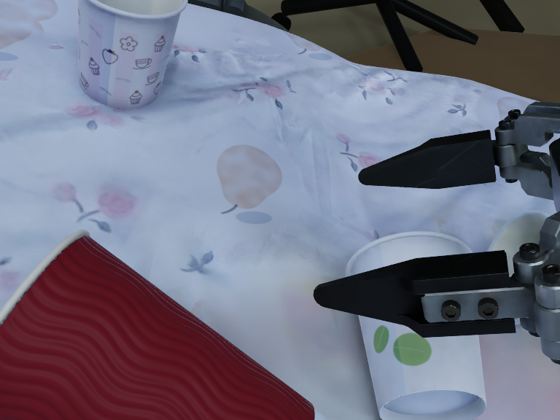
How far away from the viewer does the spot at pixel column 363, row 302 sit in inches? No need to be exact. Answer in a sentence.
The distance from the camera to the spot at pixel column 363, row 302 is 7 inches.
I need to know which of the spot at pixel column 256, row 393 and the spot at pixel column 449, row 265 is farther from the camera. Answer in a sentence.
Between the spot at pixel column 256, row 393 and the spot at pixel column 449, row 265, the one lying at greater depth is the spot at pixel column 256, row 393.
I'd like to know the distance between the spot at pixel column 449, row 265 and the spot at pixel column 256, row 393. (in inches) No need to be exact. Answer in a sentence.
A straight line from the spot at pixel column 449, row 265 to the spot at pixel column 256, row 393 would be 4 inches long.
From this vantage point, how far off is the spot at pixel column 408, row 290 in inches? No need to be exact. Answer in a sentence.
The depth of the spot at pixel column 408, row 290 is 7 inches.
I want to know how far the spot at pixel column 169, row 304 is from the camera. (in inches) No need to be exact. Answer in a sentence.
The spot at pixel column 169, row 304 sits 9 inches from the camera.
What is the distance between the camera and the spot at pixel column 559, row 170 in inches? No need to be exact. Answer in a sentence.
Looking through the camera, the spot at pixel column 559, row 170 is about 8 inches away.
